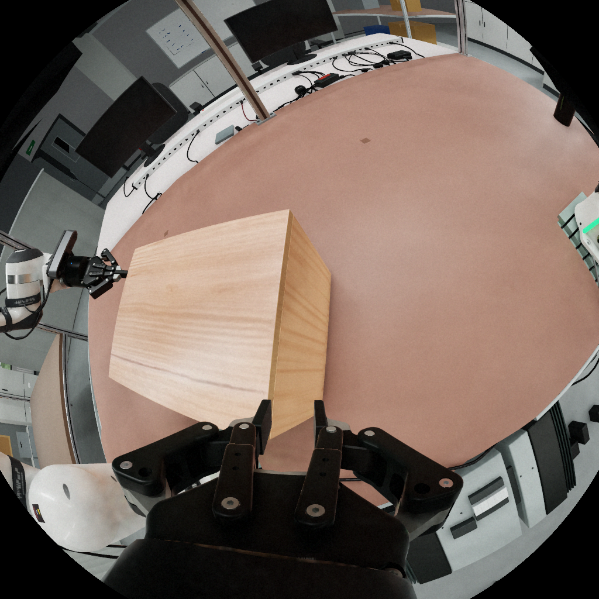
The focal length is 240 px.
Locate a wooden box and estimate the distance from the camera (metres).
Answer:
[218, 305], 0.265 metres

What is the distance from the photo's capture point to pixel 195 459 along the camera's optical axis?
3.77 inches

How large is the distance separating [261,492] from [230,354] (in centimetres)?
18.8

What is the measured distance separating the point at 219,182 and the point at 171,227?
0.227 m

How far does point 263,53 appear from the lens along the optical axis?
815 mm

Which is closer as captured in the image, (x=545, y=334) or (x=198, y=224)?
(x=545, y=334)

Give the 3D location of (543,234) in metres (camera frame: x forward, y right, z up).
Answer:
(0.301, 0.521, 0.138)

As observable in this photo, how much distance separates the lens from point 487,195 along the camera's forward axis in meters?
0.372

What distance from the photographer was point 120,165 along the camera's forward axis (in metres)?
1.023

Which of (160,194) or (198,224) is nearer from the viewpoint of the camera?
(198,224)

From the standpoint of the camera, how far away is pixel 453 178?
0.412 m

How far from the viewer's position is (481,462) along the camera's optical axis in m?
0.483

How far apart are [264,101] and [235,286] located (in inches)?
41.77

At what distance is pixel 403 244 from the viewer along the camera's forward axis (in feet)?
1.370

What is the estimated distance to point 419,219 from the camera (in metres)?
0.418

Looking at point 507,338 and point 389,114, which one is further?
point 389,114

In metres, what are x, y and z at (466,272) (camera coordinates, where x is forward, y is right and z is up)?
(0.358, 0.306, 0.050)

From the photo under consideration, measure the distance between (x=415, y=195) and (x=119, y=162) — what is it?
1.607 meters
